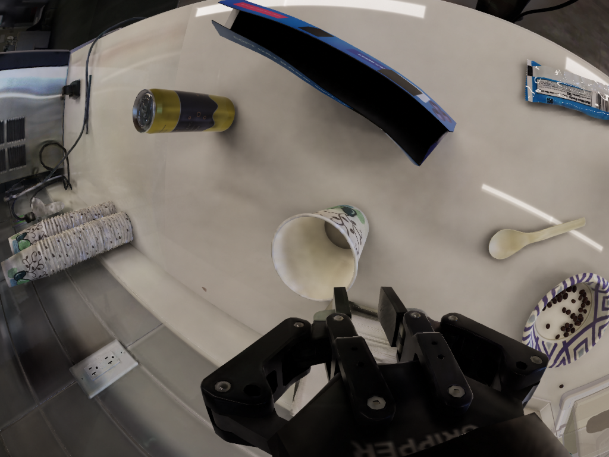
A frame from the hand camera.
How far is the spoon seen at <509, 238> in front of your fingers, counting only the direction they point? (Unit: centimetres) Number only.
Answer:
9.9
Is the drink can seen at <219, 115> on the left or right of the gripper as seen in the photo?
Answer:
left
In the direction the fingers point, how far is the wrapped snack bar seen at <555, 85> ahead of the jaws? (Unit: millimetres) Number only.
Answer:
46
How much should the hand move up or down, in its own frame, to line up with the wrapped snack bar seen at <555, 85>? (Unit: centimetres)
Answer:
19.6 up
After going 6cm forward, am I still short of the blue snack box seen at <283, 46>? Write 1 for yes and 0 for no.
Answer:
1
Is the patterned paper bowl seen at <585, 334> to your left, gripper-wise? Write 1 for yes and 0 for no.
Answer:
0
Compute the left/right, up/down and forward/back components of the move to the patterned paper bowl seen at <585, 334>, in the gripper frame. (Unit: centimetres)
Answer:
35.8 right, 10.7 down, 2.9 forward
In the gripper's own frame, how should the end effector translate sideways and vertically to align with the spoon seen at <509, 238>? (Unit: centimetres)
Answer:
20.4 right, 1.8 up
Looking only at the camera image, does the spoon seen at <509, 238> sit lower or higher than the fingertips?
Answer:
higher
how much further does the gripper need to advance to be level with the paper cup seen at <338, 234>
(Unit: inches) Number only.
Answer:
7.3
